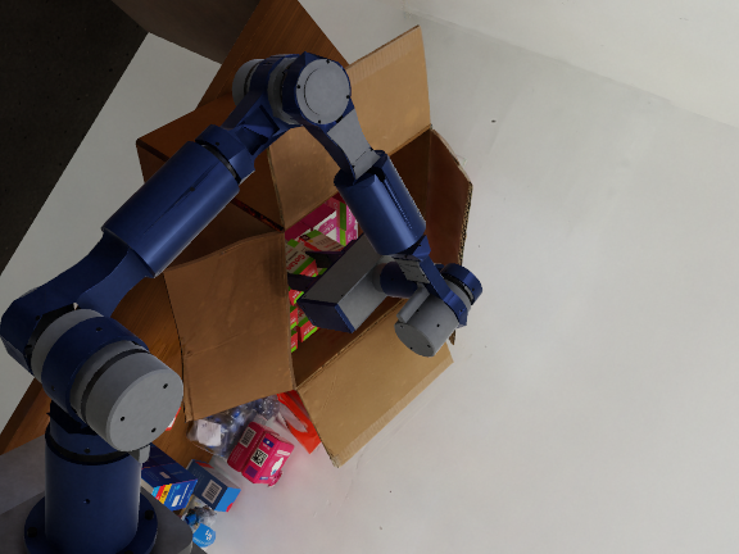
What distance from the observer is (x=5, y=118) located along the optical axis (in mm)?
1920

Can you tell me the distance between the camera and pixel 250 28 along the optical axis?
4.291 ft

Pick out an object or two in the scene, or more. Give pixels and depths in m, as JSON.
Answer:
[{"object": "pink pad pack", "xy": [254, 437], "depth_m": 1.597}, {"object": "blue box", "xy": [222, 489], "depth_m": 1.627}]

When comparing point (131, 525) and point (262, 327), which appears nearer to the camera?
point (131, 525)

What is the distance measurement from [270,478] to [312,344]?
0.404 metres

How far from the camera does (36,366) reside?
70.0 centimetres

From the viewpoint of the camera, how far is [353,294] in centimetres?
103.9

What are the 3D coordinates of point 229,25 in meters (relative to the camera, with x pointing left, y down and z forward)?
(0.262, -0.470, 1.620)

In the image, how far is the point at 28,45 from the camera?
188.7cm

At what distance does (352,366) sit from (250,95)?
618 mm

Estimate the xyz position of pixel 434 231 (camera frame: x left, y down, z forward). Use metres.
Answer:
(-0.099, -0.069, 1.329)

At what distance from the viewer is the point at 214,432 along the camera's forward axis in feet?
5.240

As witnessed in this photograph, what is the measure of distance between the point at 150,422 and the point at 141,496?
7.34 inches

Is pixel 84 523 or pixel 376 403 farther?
pixel 376 403

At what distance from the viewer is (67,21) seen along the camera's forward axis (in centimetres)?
193.8

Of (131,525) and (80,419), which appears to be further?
(131,525)

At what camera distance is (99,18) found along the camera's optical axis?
2.002 metres

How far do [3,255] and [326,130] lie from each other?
152.7 cm
